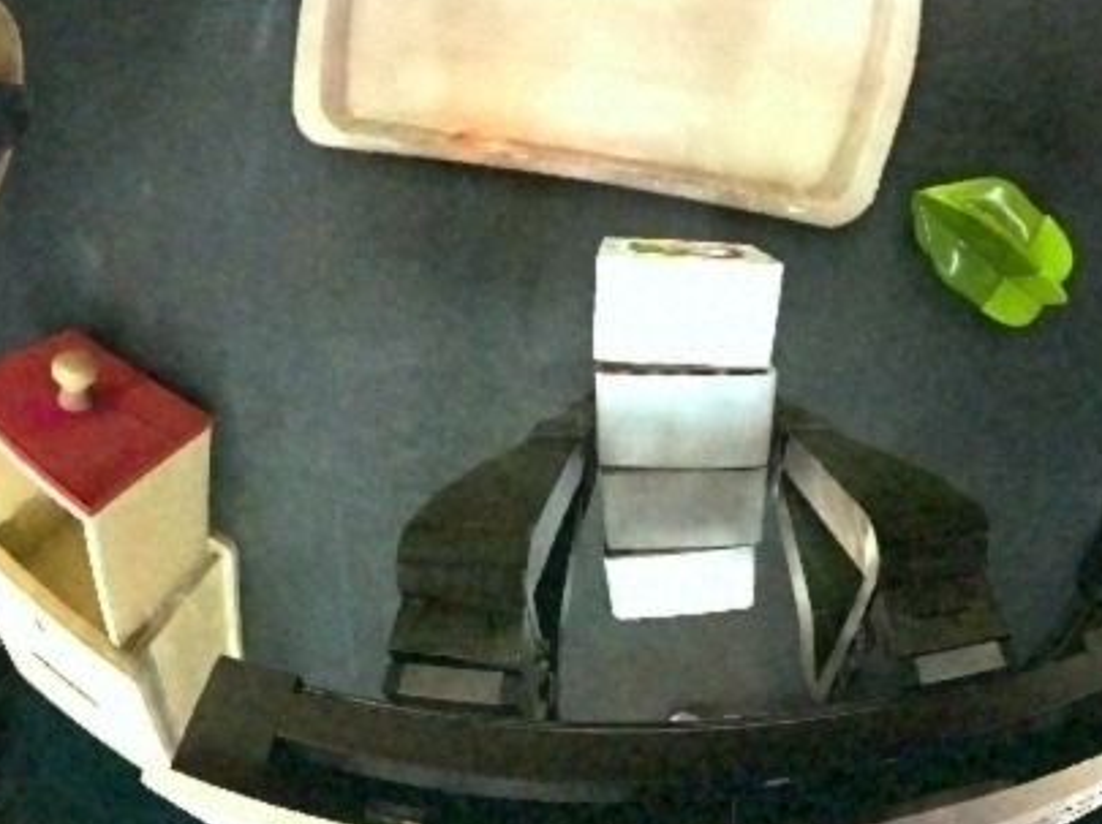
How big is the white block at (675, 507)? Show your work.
Actual span ≈ 3.6 cm
Opposite edges: (604, 507), (764, 507)
Apparent span = 764 - 604 = 160 px
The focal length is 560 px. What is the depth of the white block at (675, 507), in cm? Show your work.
Distance = focal length · actual span / apparent span = 560 · 3.6 / 160 = 12.6 cm
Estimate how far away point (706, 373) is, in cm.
11.0
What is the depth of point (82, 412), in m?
0.159
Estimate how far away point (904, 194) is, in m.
0.193
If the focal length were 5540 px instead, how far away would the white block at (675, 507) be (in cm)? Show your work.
Distance = focal length · actual span / apparent span = 5540 · 3.6 / 160 = 124.7 cm
